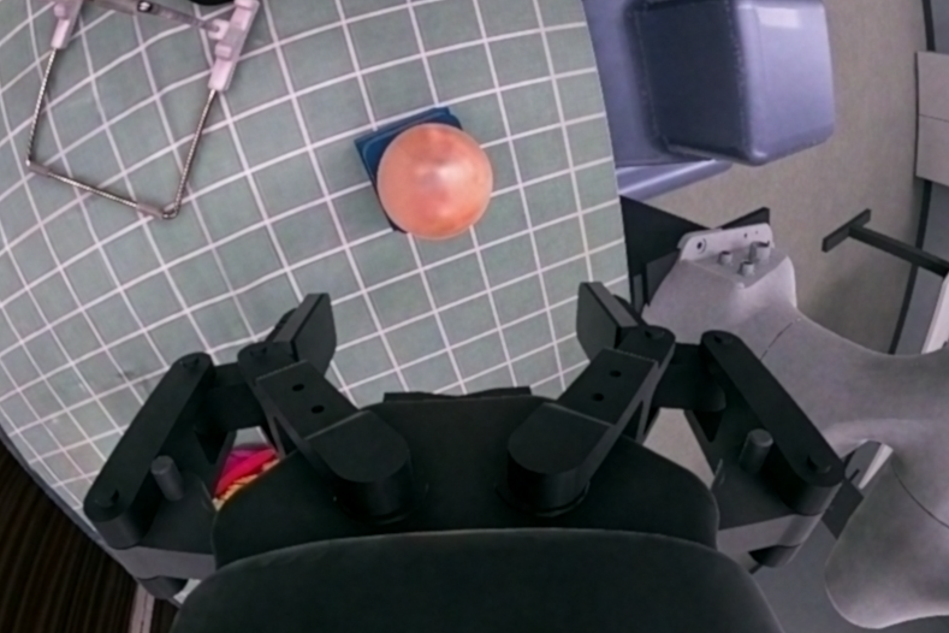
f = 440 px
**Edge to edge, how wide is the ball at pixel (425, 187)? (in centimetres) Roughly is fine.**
~6 centimetres

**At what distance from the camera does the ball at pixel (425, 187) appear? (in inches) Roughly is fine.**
~8 inches

